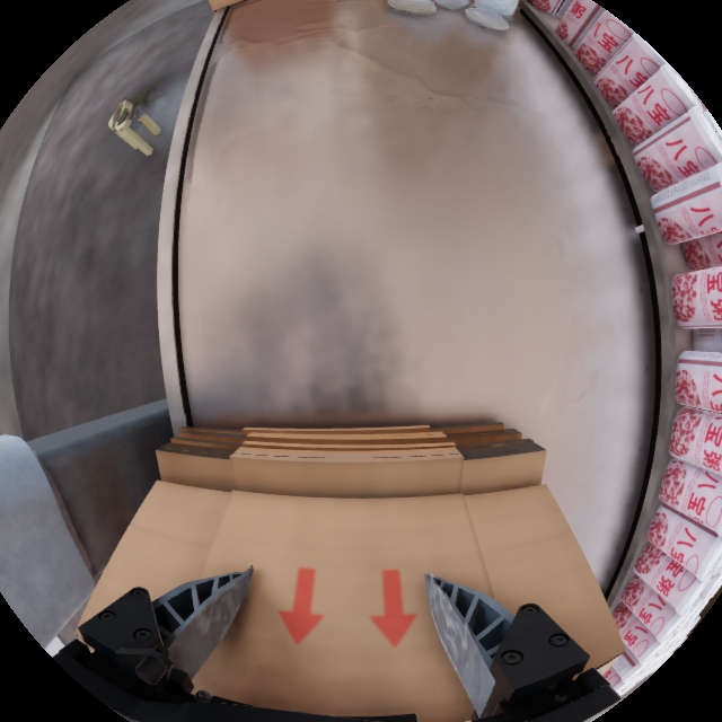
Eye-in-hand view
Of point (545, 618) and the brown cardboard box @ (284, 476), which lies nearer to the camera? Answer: point (545, 618)
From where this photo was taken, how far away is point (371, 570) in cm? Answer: about 11.6 cm
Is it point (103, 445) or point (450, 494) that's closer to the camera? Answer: point (450, 494)
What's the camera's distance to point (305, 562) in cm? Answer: about 12.0 cm
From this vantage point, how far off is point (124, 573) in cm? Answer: about 9.1 cm
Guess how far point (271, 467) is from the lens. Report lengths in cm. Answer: about 16.3 cm
